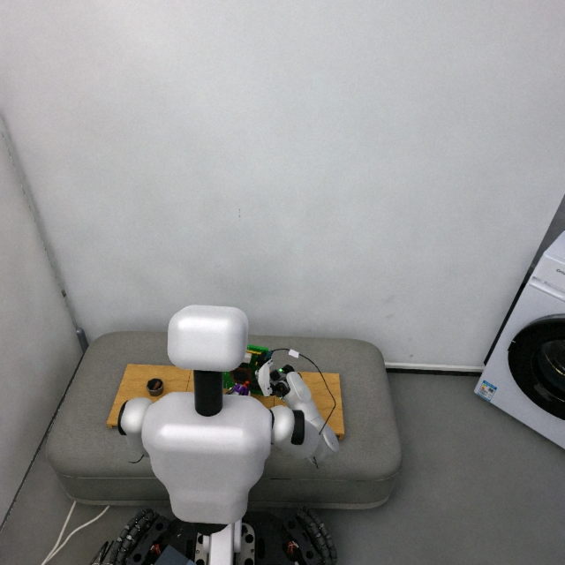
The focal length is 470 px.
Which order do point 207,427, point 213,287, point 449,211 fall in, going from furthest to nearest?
point 213,287
point 449,211
point 207,427

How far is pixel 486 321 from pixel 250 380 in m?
1.08

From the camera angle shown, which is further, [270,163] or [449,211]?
[449,211]

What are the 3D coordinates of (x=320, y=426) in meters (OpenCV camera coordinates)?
(0.102, 0.384, 1.246)

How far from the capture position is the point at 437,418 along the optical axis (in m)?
2.00

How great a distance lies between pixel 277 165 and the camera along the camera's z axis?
154.6cm

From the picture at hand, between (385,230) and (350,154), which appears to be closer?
(350,154)

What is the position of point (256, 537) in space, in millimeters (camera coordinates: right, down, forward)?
(-82, 804, 1480)

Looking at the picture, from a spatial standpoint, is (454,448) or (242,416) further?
(454,448)

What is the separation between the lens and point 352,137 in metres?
1.48

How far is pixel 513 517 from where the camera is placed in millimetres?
1693

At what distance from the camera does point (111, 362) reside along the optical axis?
5.651ft

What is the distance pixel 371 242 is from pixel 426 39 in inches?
27.00

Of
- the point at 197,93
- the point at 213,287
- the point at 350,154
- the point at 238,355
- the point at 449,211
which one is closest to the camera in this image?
the point at 238,355

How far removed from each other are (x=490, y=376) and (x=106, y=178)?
169.1 cm

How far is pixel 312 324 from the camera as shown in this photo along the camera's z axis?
2011 mm

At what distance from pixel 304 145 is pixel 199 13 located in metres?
0.47

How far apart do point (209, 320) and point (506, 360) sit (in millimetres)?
1421

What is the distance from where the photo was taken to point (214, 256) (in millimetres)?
1789

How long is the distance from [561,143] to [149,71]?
1.28 m

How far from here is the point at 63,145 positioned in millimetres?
1516

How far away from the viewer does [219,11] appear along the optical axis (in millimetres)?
1263

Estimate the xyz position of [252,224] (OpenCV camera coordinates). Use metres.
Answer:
(-0.107, -0.209, 1.695)
